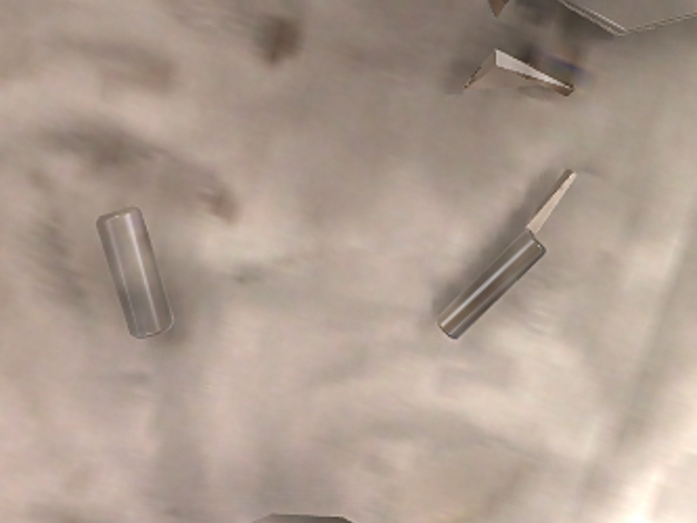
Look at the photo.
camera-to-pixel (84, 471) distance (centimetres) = 12
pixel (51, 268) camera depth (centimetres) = 11
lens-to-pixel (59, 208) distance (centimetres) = 11
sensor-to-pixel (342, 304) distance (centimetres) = 12
